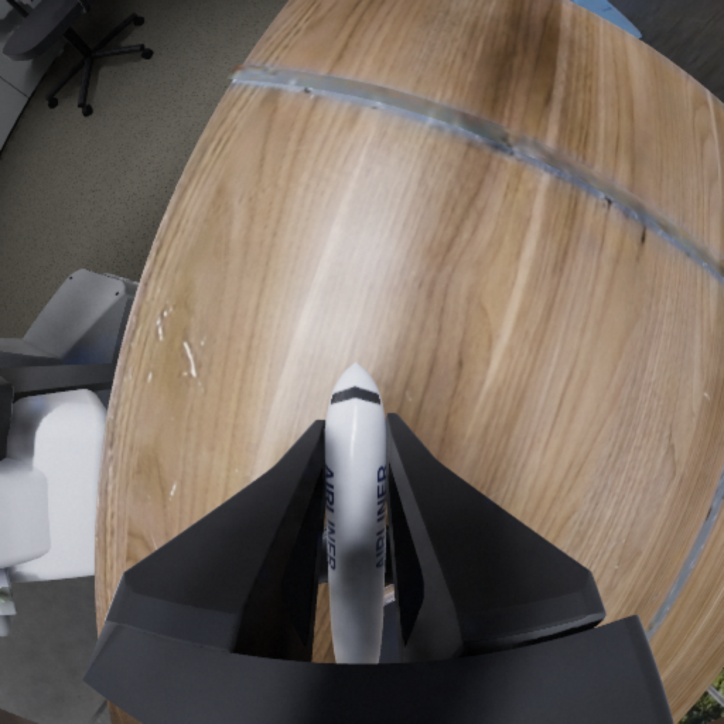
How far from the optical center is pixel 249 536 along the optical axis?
5.0 cm

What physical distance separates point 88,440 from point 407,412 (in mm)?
473

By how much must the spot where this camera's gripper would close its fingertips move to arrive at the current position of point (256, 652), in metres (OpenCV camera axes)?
(-0.012, 0.017, -0.073)

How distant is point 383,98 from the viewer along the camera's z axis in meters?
0.193

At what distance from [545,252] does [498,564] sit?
19.9cm

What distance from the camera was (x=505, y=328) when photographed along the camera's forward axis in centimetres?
19.4

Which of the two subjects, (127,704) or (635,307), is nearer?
(127,704)

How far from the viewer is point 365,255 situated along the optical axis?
0.195 meters

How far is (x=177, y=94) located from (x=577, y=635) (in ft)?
5.507

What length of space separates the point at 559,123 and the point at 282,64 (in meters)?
0.193

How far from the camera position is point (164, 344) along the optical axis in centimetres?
19.9

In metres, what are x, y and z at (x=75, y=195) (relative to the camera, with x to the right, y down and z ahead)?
(-1.163, -0.675, 1.084)

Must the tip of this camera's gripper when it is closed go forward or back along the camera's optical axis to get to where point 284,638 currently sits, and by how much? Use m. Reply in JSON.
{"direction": "back", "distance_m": 0.059}

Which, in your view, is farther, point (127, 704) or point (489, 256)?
point (489, 256)

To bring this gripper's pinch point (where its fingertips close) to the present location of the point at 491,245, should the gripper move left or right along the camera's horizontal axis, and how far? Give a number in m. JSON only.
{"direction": "right", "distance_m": 0.075}

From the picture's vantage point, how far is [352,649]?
9.9 cm

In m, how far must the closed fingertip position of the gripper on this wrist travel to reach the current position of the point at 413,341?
0.096

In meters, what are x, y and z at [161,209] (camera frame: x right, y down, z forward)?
(-0.688, -0.523, 1.075)

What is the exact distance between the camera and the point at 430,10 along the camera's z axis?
0.190 m

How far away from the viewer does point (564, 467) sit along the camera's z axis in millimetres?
195

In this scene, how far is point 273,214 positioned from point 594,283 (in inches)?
7.70

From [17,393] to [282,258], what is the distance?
18.07 inches

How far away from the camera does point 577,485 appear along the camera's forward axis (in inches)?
7.66

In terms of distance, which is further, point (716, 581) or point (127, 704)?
point (716, 581)

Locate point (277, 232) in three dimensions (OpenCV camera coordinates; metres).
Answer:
(-0.047, -0.073, 0.196)
